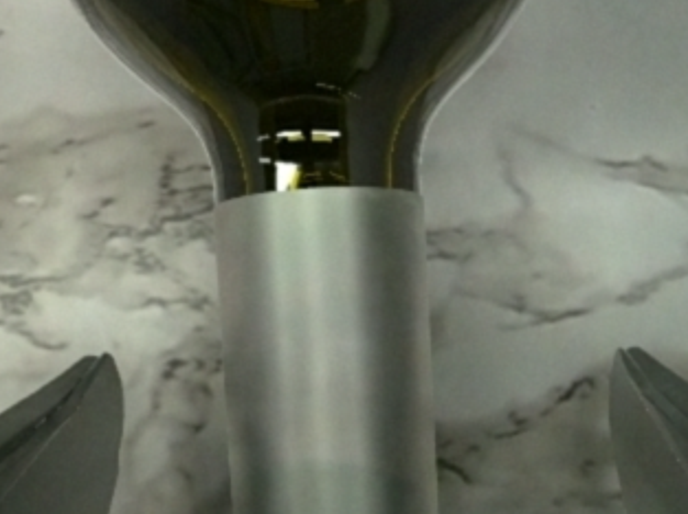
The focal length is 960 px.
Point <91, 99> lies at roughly one hundred seventy-seven millimetres from the camera.
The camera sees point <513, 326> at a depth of one hundred sixty-six millimetres.
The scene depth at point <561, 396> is one hundred sixty-four millimetres.
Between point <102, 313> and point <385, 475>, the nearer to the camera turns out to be point <385, 475>.
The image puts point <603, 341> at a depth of one hundred sixty-four millimetres.
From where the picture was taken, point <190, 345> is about one hundred seventy millimetres away.
